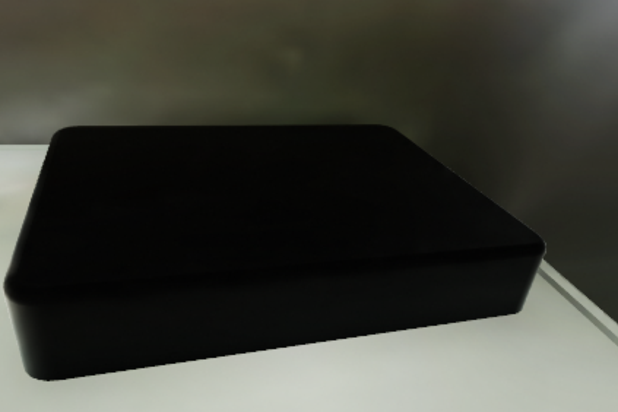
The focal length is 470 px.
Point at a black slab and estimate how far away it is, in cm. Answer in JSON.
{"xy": [117, 241], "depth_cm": 13.8}
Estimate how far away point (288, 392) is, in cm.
13.8
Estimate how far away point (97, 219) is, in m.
0.145
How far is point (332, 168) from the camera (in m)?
0.197
